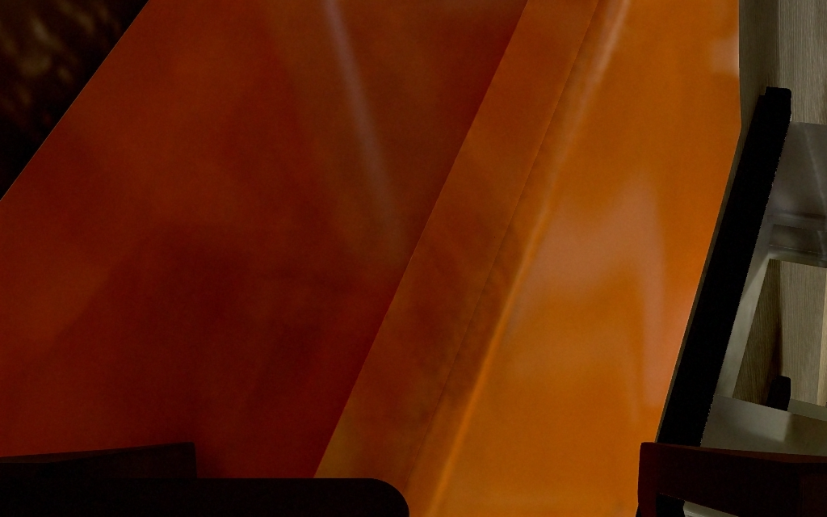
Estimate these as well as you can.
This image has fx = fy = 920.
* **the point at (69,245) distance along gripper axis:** 7.0 cm
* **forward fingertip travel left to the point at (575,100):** 6.6 cm
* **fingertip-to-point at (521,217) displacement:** right: 2.6 cm / up: 5.2 cm / forward: 3.6 cm
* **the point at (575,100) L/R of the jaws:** right
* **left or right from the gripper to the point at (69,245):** left
